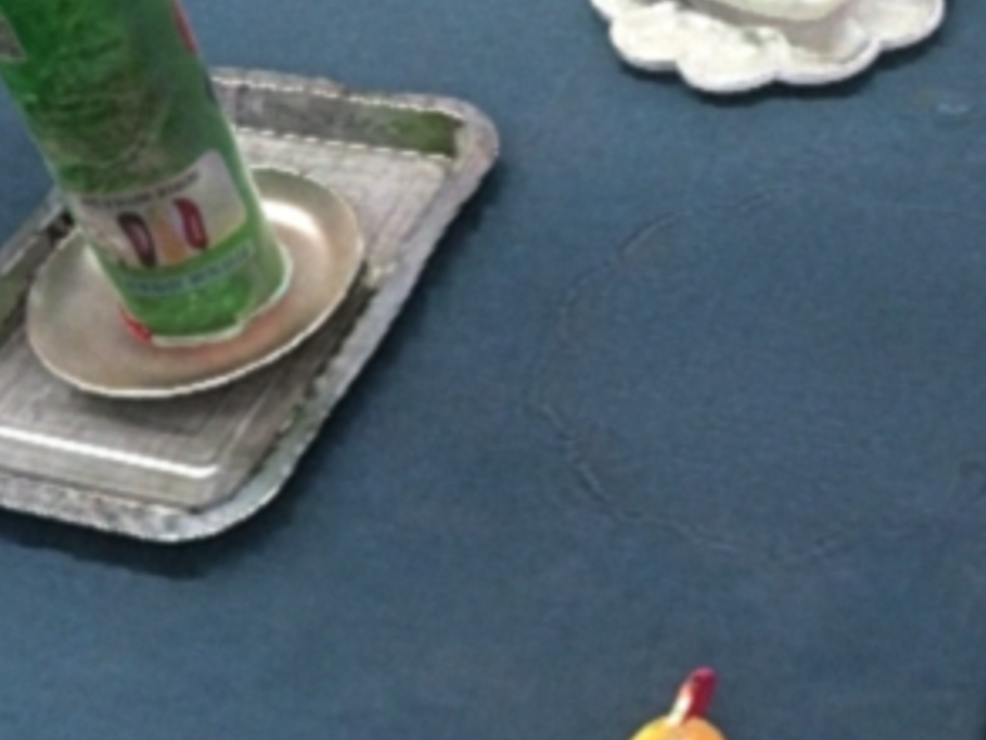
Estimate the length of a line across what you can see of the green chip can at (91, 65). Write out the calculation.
Real size: about 6.7 cm
Opposite edges: (13, 107), (184, 16)
Size in the image = sqrt((184 - 13)^2 + (107 - 16)^2) = 194 px
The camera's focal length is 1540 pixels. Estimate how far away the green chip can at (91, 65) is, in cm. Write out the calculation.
Depth = focal length * real size / size in the image = 1540 * 6.7 / 194 = 53.2 cm
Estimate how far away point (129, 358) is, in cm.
62.0
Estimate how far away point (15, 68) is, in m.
0.524
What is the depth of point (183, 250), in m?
0.585
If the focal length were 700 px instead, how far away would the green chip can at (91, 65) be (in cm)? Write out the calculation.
Depth = focal length * real size / size in the image = 700 * 6.7 / 194 = 24.2 cm
